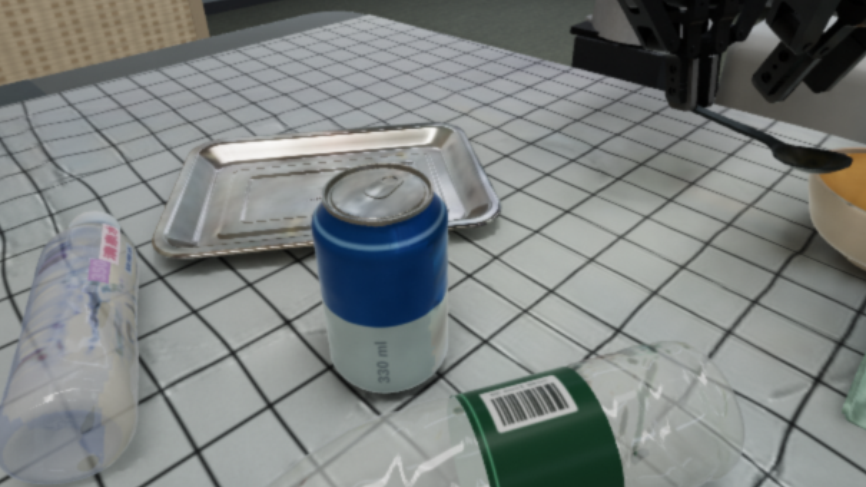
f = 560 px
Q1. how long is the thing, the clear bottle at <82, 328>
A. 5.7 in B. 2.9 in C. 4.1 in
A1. A

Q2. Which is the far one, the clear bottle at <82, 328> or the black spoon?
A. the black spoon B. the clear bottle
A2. A

